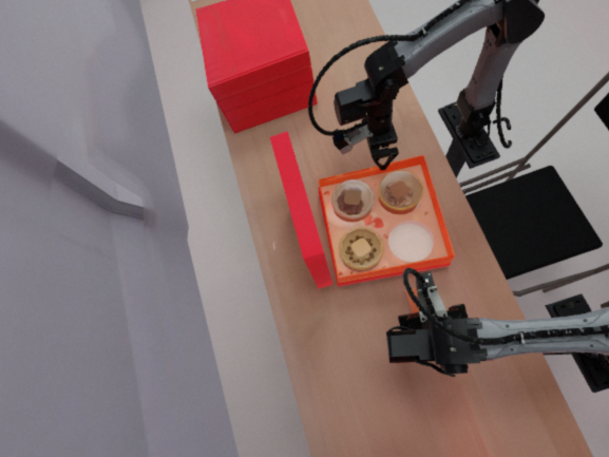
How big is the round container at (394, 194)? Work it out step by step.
Actual span: about 11.2 cm
Edge pixels: (378, 190), (422, 190)
Span in pixels = 422 - 378 = 44 px
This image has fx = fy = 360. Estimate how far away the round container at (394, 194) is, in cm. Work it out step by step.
Distance = focal length * actual span / span in pixels = 360 * 11.2 / 44 = 91.6 cm
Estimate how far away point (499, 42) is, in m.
0.684
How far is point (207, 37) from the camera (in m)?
1.014
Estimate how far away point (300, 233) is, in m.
0.710
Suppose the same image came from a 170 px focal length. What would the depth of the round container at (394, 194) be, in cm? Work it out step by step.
Distance = focal length * actual span / span in pixels = 170 * 11.2 / 44 = 43.3 cm
